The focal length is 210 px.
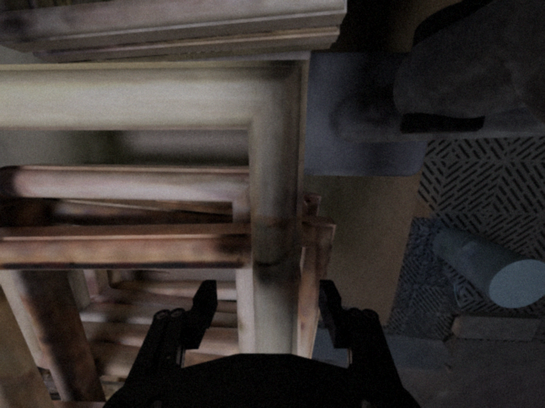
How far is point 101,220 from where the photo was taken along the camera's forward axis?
0.26 meters

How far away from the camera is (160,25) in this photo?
276 mm

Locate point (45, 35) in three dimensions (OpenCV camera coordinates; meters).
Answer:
(-0.312, -0.232, 0.284)

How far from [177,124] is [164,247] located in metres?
0.12

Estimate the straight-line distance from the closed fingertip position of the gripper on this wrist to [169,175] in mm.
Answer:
156

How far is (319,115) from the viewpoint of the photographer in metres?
0.84

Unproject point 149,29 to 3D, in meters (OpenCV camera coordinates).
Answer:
(-0.166, -0.236, 0.279)

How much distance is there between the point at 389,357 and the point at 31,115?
213 mm

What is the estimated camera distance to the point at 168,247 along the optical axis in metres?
0.18

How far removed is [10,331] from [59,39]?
36.7 cm

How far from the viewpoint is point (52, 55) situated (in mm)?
330

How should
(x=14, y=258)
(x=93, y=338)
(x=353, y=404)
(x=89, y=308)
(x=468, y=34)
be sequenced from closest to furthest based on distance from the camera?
(x=353, y=404) → (x=14, y=258) → (x=468, y=34) → (x=93, y=338) → (x=89, y=308)

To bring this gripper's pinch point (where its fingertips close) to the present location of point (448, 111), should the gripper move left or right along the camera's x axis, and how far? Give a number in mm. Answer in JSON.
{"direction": "right", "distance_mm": 233}

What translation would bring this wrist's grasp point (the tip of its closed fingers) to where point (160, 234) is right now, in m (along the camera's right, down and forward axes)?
(-0.102, -0.027, 0.069)

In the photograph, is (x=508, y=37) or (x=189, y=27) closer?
(x=508, y=37)

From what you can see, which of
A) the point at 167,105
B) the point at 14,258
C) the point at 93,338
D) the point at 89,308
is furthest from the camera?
the point at 89,308

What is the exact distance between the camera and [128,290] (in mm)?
485

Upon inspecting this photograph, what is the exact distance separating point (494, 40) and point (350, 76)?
2.327 ft

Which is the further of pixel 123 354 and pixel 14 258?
pixel 123 354

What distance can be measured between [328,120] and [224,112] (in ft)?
2.73

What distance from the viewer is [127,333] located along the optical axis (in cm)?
39.2

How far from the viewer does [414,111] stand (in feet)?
1.01

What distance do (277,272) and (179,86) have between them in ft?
0.40

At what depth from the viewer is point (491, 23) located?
0.628 ft

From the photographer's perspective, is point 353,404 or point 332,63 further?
point 332,63

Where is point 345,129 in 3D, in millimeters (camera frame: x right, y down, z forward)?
(256, -261, 721)

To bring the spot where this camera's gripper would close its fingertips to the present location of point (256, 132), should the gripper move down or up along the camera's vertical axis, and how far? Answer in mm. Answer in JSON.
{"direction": "up", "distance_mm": 95}
